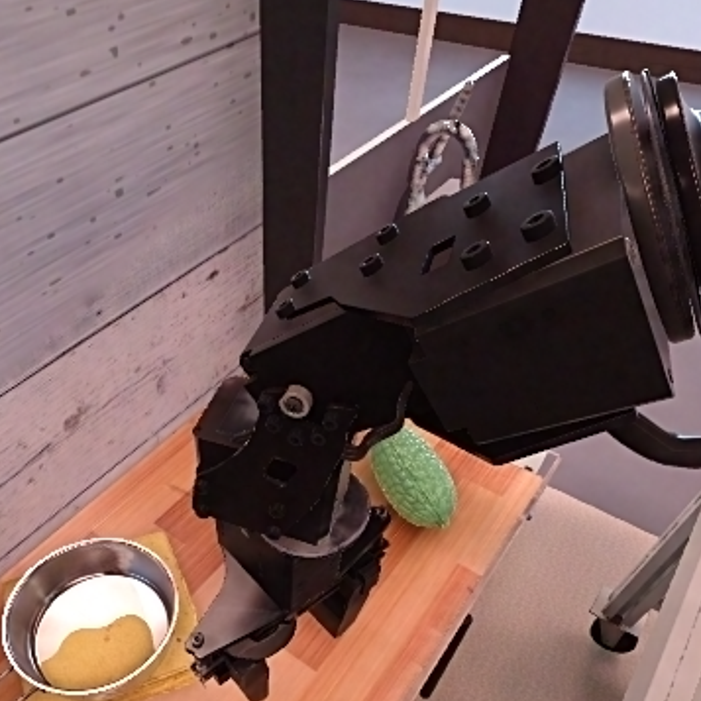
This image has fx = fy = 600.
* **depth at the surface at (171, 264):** 15 inches
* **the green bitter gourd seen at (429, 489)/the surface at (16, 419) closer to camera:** the surface at (16, 419)
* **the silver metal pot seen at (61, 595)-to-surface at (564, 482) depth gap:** 32 inches
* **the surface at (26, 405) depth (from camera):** 12 inches
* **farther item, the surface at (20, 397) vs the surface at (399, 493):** the surface at (399, 493)
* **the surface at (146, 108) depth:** 13 inches
